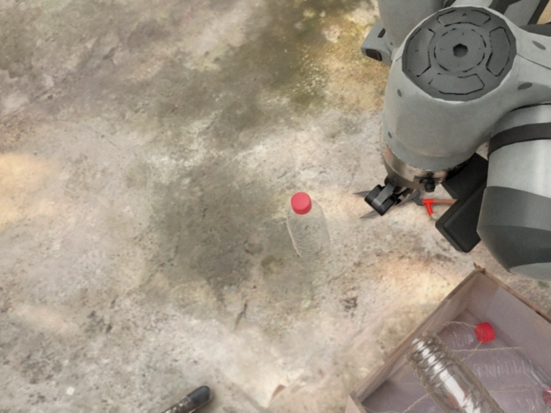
### If you measured from the camera, would the spot at 290,296 or the clear plastic bottle located at 437,364 be closer?
Should be the clear plastic bottle located at 437,364.

### Given the spot at 187,314 and the spot at 36,18, return the one farther from the camera.
My answer is the spot at 36,18.

### I want to know how far the spot at 83,283 is from the camera.
About 106.5 cm from the camera.

### Identify whichever of the spot at 37,215 and the spot at 482,10 lies farther from the camera.
The spot at 37,215, it's more distant.

### From this vantage point, how far off is the spot at 112,206?
Roughly 112.9 cm from the viewpoint.

### How far do you reckon the spot at 482,10 is from the clear plastic bottle located at 437,364?
roughly 52.5 cm

